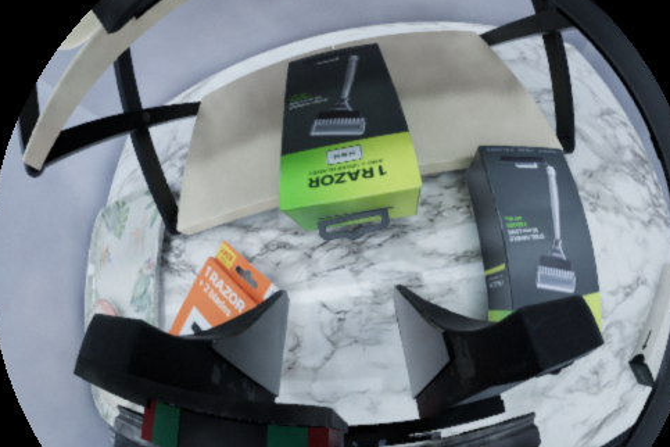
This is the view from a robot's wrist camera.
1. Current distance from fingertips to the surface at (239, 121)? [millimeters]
265 mm in a straight line.
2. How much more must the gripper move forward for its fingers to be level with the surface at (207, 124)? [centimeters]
Roughly 25.2 cm.
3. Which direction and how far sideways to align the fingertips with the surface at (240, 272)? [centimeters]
About 11.0 cm left, I think.
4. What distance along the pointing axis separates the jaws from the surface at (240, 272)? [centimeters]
7.6 cm more.
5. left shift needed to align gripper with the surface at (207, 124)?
Yes.
